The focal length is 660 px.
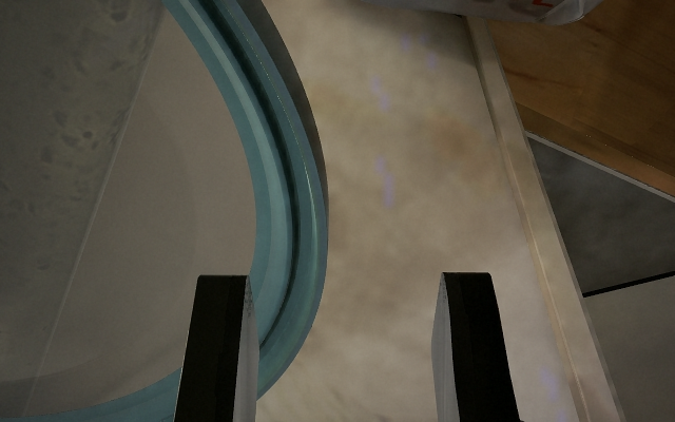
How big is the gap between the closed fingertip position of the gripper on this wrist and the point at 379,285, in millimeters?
381

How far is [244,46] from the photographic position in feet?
0.429

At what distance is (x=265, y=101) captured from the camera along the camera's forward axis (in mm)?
140

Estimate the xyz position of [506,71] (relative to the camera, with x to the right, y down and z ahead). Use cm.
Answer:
(29.0, -23.9, 112.6)

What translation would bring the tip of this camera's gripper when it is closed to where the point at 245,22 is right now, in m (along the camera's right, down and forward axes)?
(-0.018, -0.050, 0.014)

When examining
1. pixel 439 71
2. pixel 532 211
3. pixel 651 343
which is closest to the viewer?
pixel 532 211

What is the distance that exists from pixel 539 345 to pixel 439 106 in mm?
307

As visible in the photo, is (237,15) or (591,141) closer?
(237,15)

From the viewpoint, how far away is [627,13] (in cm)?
105.2

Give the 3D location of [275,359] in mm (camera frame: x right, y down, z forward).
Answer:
(-18, 44, 197)

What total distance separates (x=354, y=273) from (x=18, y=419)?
0.891 ft

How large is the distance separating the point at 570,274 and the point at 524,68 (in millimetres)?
617

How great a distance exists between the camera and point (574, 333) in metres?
0.536

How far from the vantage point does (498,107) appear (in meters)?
0.775

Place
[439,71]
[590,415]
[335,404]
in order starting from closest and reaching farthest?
[335,404]
[590,415]
[439,71]

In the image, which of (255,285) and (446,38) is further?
(446,38)

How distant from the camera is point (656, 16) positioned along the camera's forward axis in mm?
1056

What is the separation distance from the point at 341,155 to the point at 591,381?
0.889ft

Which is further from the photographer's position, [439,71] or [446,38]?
[446,38]

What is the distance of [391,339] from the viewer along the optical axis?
45.2cm

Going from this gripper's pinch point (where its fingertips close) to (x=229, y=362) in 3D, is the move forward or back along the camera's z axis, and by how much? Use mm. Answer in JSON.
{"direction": "back", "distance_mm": 20}

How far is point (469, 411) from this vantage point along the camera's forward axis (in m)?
0.080

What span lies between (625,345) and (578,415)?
1006mm

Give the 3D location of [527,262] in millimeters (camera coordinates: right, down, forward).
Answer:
(172, 46, 595)

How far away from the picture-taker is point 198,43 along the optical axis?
137mm

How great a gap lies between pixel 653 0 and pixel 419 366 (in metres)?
0.858

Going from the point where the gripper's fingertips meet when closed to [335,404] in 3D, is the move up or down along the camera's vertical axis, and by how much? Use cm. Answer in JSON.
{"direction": "down", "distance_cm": 10.0}
